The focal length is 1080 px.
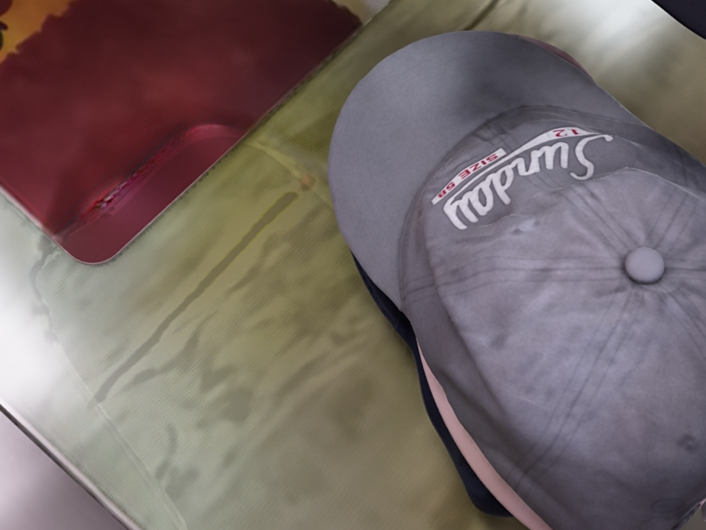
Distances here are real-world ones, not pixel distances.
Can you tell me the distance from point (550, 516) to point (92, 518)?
0.658 metres

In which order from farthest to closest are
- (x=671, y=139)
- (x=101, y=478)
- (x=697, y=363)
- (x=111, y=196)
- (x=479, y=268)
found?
(x=671, y=139) → (x=111, y=196) → (x=101, y=478) → (x=479, y=268) → (x=697, y=363)

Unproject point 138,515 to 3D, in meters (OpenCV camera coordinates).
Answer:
(-0.112, 0.130, 0.560)

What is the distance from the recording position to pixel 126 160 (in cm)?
63.0

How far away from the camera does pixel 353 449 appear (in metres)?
0.584

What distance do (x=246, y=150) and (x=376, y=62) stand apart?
103 millimetres

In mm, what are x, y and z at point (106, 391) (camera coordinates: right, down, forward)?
(-133, 68, 582)

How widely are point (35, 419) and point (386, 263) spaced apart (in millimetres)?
206

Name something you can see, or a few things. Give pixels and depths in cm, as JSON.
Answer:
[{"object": "grey baseball cap", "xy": [639, 358], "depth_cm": 42.8}]

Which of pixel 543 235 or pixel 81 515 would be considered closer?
pixel 543 235

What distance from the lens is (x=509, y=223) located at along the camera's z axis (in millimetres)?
458

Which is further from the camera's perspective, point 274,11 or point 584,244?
point 274,11

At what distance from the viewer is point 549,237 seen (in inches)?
17.54

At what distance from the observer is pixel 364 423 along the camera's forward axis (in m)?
0.590

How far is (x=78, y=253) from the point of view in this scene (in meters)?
0.606

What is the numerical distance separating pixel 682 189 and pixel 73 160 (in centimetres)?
34.5

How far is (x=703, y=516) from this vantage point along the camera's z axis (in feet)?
1.621

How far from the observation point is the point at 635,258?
1.407ft
